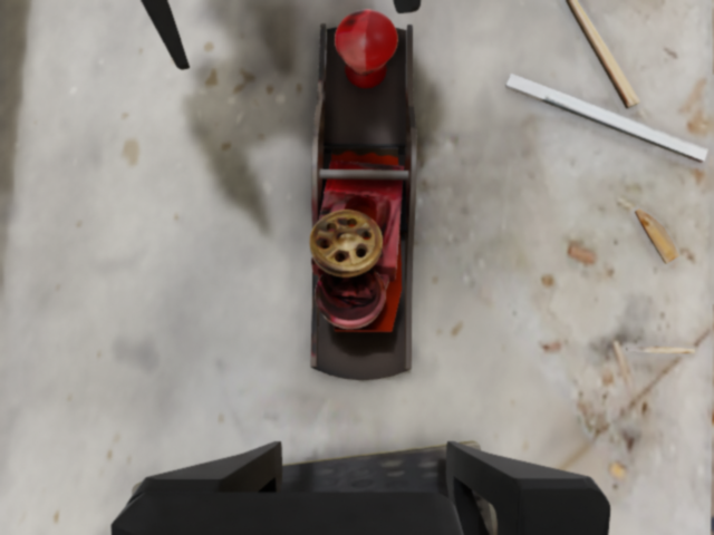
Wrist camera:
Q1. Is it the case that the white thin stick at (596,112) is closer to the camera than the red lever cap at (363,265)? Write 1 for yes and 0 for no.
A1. 0

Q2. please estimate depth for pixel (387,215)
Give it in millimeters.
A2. 250 millimeters.

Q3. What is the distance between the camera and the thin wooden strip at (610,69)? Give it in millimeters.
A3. Somewhere near 293 millimeters.

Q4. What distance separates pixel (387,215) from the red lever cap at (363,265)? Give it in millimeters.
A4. Somewhere around 43 millimeters.

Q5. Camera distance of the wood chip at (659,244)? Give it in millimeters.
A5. 279 millimeters.

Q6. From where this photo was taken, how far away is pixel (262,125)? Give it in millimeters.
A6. 293 millimeters, roughly.

